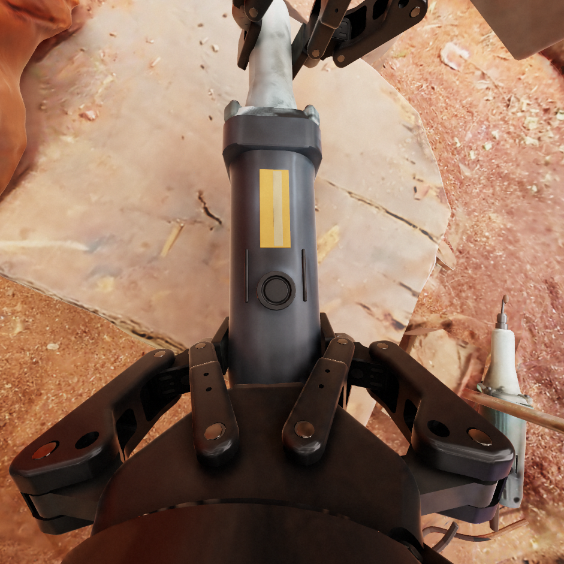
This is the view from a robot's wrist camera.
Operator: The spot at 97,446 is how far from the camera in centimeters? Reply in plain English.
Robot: I'd estimate 6.6 cm.
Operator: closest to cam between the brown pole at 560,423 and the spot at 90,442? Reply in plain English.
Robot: Should be the spot at 90,442.
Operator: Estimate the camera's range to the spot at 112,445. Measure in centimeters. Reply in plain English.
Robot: The depth is 6.9 cm.
